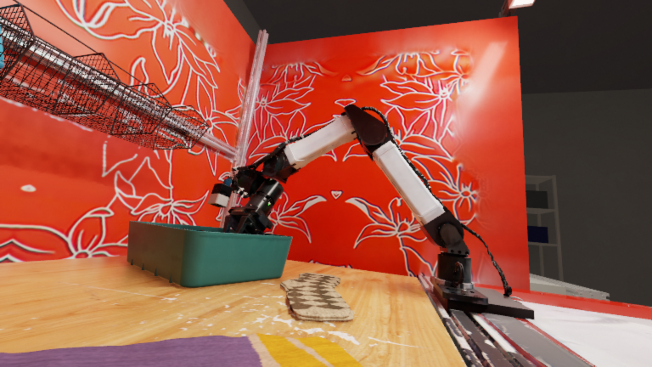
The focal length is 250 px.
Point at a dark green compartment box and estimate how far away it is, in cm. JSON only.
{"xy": [254, 262], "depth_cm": 47.0}
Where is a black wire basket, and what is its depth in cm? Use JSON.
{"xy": [121, 133], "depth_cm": 57.1}
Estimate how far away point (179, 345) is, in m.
0.197
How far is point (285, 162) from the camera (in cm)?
62.8
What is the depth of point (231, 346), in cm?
20.7
